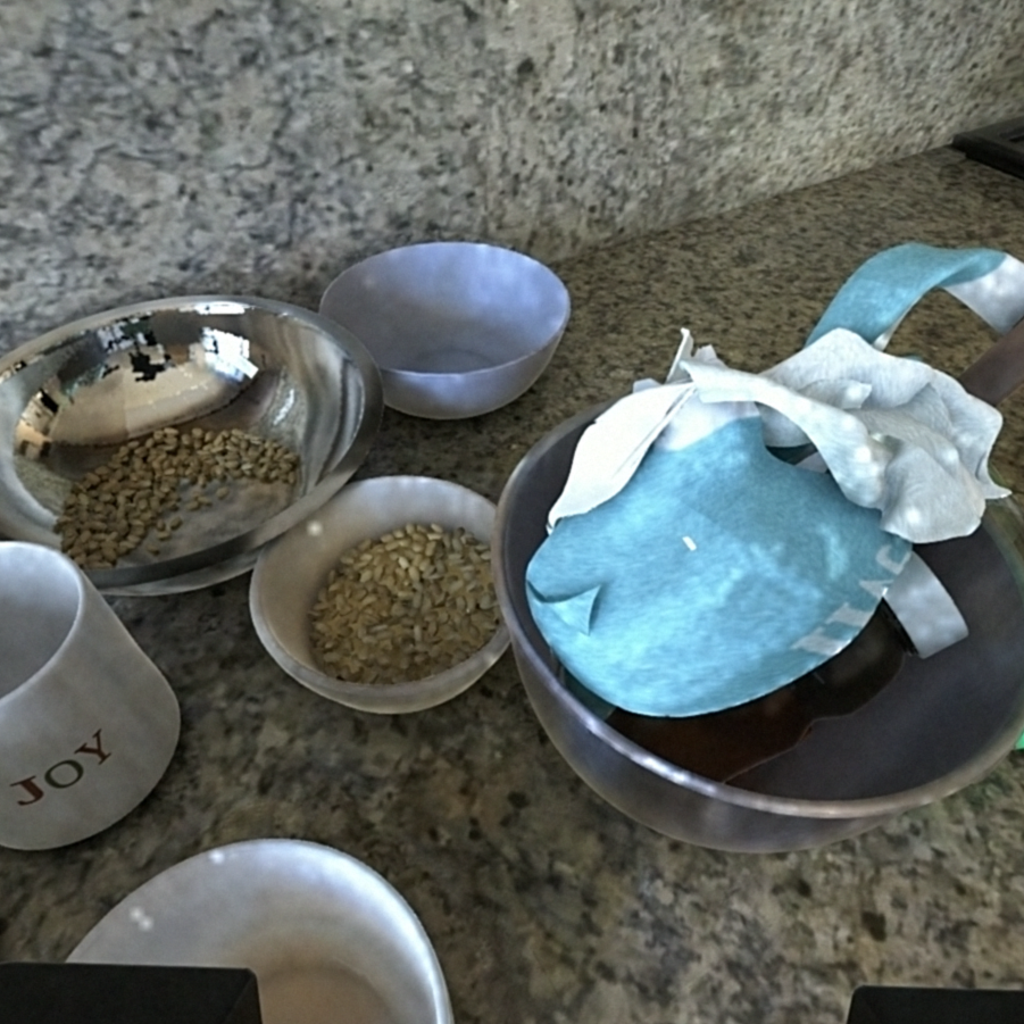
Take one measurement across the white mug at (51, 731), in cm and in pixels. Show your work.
True size ~ 12.6 cm
Edge pixels: (51, 548), (51, 847)
Apparent size = 847 - 548 = 299 px
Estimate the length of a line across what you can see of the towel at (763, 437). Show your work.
True size ~ 10.5 cm
Edge pixels: (680, 345), (893, 581)
Apparent size = sqrt((893 - 680)**2 + (581 - 345)**2) = 318 px
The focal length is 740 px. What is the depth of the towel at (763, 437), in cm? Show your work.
Distance from the camera = focal length * true size / apparent size = 740 * 10.5 / 318 = 24.4 cm
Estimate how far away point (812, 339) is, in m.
0.285
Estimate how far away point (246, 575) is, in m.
0.429
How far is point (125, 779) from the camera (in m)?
0.318
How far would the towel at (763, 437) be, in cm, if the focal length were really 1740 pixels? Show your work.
Distance from the camera = focal length * true size / apparent size = 1740 * 10.5 / 318 = 57.5 cm
